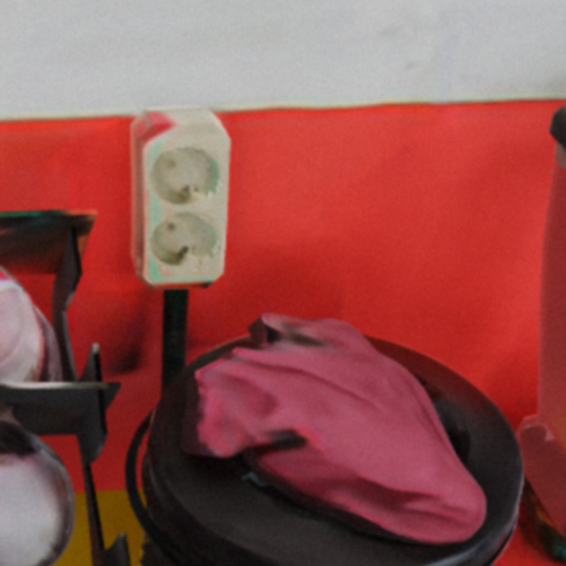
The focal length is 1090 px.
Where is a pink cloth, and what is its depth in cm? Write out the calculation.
Pixel: (278, 404)
Edges: (213, 362), (481, 488)
Span in the image = sqrt((481 - 213)**2 + (488 - 362)**2) = 296 px
Physical span ~ 15.8 cm
Distance = focal length * physical span / span in the image = 1090 * 15.8 / 296 = 58.2 cm
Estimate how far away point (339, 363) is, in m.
0.603
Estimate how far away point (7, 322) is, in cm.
54.4
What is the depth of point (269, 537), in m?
0.560
